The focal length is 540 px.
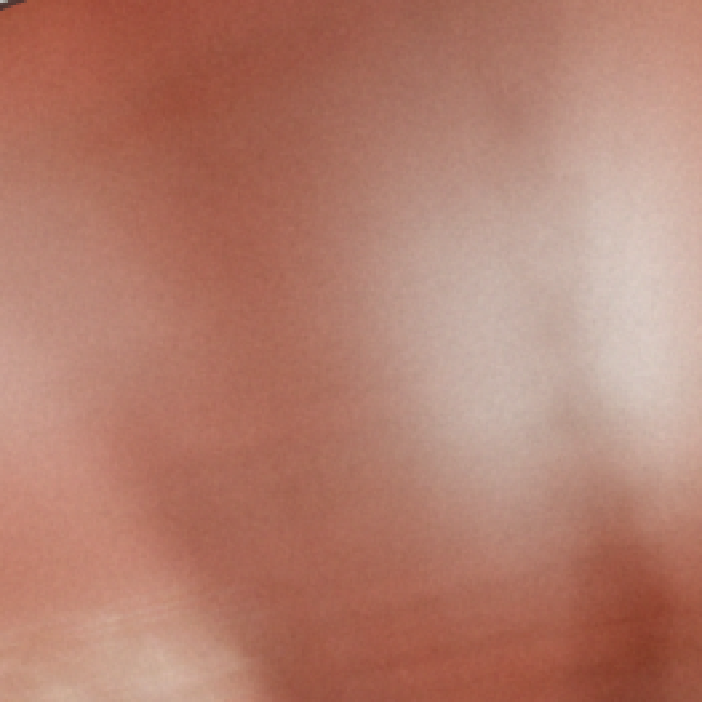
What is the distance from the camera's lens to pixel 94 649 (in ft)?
0.38

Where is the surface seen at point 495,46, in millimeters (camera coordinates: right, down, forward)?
(20, -34, 77)

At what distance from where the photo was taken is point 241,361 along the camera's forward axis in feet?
0.31

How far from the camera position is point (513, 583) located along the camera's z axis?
89 millimetres

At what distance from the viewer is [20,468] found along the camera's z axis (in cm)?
10.9

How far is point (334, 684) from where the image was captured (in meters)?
0.10

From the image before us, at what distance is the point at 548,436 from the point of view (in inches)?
3.26

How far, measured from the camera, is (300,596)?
0.10 metres

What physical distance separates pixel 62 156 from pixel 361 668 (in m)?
0.09

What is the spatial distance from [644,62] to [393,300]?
0.04 meters

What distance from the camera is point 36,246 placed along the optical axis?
98mm

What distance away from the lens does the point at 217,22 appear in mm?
86

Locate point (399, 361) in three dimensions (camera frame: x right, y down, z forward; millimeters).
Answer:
(9, 3, 87)

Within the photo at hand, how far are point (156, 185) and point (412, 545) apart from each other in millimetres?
63

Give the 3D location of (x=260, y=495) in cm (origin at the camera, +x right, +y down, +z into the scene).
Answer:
(-1.4, 2.7, 9.9)
